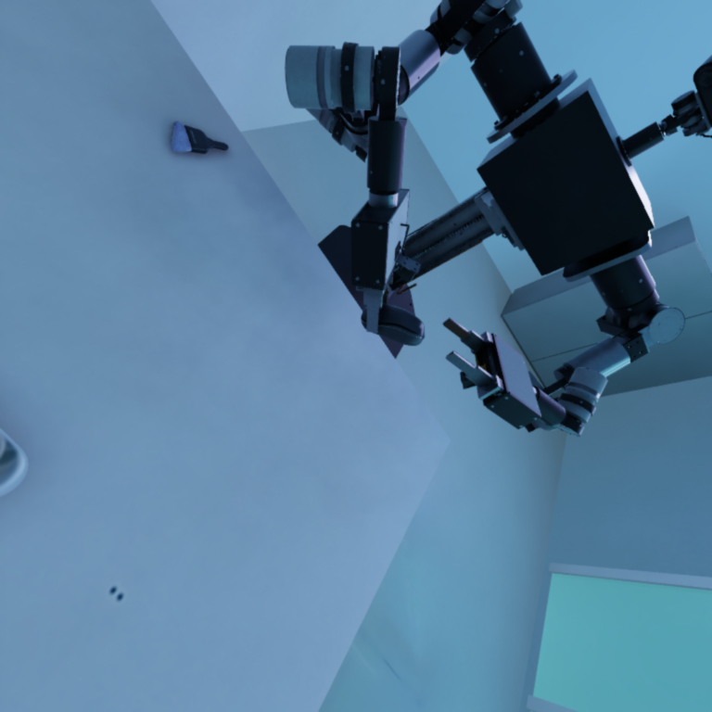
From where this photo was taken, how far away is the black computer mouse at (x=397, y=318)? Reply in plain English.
It's roughly 57.5 cm from the lens.
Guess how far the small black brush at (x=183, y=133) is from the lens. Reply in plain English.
It's roughly 63.5 cm from the lens.
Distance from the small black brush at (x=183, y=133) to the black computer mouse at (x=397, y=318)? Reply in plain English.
Just about 46.6 cm.
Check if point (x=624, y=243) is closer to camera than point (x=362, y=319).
No.
